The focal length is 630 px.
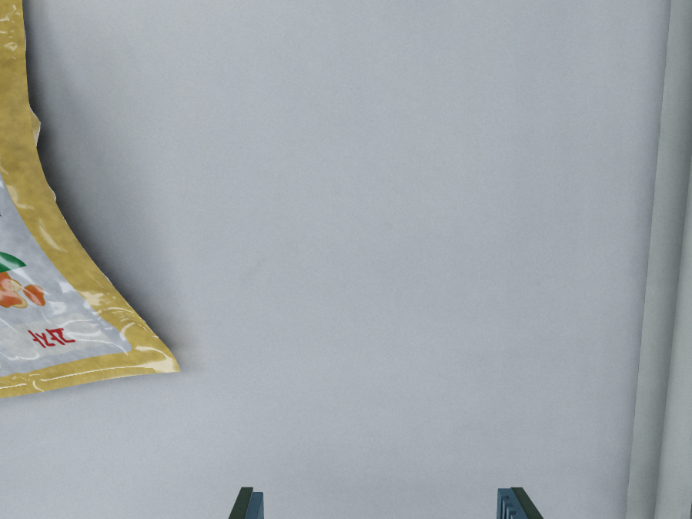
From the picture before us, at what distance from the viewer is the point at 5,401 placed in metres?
0.40

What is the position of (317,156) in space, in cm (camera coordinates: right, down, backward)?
(-1.4, -4.9, -30.1)

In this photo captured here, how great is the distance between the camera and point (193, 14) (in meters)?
0.30

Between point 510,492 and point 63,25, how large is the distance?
11.95 inches

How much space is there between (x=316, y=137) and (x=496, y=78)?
0.09 metres

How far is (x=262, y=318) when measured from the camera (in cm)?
33.3

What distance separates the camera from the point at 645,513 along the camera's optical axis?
298mm

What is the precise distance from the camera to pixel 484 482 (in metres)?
0.32

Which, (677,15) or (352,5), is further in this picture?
(352,5)

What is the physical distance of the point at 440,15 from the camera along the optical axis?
0.27 metres

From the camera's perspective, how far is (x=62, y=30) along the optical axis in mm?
322

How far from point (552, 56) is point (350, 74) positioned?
87 mm

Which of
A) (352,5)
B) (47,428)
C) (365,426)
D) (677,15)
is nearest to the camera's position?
(677,15)

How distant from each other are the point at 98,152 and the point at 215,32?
3.72 inches

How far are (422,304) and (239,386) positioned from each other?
117 millimetres

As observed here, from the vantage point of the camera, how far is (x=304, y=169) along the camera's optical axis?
0.998 feet

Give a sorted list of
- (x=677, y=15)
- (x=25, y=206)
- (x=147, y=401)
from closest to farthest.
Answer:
(x=677, y=15), (x=25, y=206), (x=147, y=401)

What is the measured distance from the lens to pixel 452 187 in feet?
0.94

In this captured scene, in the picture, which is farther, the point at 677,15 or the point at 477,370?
the point at 477,370

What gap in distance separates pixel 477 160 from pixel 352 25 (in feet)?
0.27

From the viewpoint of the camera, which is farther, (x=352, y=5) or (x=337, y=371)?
(x=337, y=371)

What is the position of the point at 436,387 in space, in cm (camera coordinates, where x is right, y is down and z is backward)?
(4.6, 6.5, -31.5)

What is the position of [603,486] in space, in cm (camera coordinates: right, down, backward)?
(12.5, 11.0, -30.3)
